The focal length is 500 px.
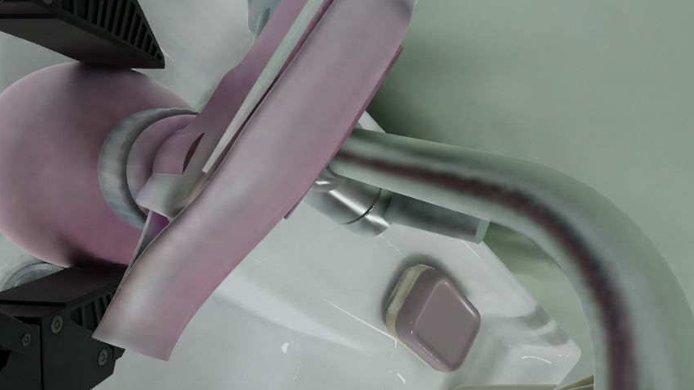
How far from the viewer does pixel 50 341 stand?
0.398ft

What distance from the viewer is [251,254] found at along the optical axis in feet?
1.14

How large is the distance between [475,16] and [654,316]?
0.29m

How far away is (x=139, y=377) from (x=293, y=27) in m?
0.43

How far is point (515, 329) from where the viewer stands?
549mm

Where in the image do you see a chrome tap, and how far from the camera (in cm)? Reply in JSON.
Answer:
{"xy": [614, 282], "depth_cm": 12.1}

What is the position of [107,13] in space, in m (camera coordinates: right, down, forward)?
(-0.071, -0.054, 0.147)

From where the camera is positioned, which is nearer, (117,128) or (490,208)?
(117,128)

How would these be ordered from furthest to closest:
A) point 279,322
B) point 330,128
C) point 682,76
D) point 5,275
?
1. point 279,322
2. point 5,275
3. point 682,76
4. point 330,128

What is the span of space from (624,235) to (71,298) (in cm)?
14.6

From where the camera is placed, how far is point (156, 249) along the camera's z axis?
0.09m

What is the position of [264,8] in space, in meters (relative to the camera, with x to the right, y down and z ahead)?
(-0.020, -0.044, 0.119)

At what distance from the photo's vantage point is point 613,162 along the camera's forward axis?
0.42m

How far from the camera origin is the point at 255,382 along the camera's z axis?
1.648ft

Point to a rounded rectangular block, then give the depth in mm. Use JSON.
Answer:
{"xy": [404, 291], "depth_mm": 425}

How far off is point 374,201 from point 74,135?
18.2cm

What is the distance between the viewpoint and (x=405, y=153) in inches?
7.36

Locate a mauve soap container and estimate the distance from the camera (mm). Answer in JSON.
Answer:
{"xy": [430, 318], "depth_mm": 424}

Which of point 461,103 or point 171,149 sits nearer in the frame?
point 171,149

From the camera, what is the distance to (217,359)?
0.48 meters
